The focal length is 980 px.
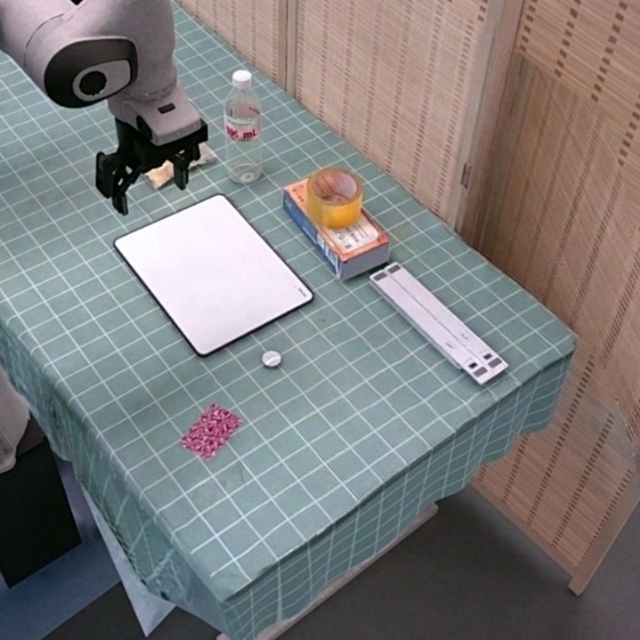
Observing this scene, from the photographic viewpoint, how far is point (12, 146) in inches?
72.44

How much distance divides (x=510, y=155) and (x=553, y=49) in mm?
217

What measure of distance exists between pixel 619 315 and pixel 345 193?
0.504m

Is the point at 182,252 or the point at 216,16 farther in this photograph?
the point at 216,16

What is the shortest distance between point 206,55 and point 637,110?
101.9cm

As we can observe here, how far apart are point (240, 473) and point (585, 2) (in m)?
0.802

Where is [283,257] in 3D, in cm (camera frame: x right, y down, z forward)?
(-6.3, -10.7, 169.0)

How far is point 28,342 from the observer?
1557 millimetres

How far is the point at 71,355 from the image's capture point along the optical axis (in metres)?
1.542

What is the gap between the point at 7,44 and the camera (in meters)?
1.125

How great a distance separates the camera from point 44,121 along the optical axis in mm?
1888

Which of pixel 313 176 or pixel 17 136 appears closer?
pixel 313 176

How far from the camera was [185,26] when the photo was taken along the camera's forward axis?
6.884ft

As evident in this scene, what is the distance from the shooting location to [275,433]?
1.466 m

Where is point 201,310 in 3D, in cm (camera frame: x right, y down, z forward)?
(-19.3, -1.6, 160.1)

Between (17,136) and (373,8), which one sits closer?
(373,8)

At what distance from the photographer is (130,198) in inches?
69.49
